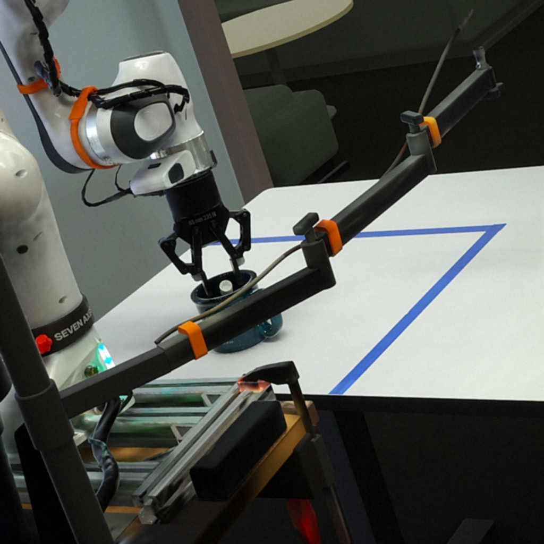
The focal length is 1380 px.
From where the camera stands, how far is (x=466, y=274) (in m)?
2.039

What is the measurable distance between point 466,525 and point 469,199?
2.502 feet

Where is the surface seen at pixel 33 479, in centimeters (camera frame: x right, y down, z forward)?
(-25.2, 22.0, 145.8)

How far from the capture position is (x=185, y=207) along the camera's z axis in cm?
193.5

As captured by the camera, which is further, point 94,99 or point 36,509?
point 94,99

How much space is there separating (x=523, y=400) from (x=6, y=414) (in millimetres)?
632

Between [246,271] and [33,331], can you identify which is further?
[246,271]

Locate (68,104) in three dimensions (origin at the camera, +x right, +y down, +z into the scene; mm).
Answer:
(-280, -229, 1889)

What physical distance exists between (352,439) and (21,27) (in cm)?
96.4

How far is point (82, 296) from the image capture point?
177.4cm

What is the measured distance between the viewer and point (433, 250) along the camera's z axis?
85.21 inches

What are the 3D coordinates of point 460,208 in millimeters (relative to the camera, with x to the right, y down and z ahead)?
(315, -106, 2298)

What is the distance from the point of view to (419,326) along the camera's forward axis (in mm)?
1924

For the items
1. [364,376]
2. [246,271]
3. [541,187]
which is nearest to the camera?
[364,376]

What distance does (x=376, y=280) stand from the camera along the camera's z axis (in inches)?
83.53

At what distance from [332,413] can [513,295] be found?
0.502 metres

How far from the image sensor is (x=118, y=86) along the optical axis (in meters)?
1.847

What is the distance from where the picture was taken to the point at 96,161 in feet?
6.136

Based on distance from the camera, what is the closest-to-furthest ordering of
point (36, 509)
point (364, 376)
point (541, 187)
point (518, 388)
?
point (36, 509), point (518, 388), point (364, 376), point (541, 187)

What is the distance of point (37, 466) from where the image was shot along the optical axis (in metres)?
1.459

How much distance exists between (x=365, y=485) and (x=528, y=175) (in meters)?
0.602

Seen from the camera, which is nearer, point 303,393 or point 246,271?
point 303,393

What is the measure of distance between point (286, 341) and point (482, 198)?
0.496 meters
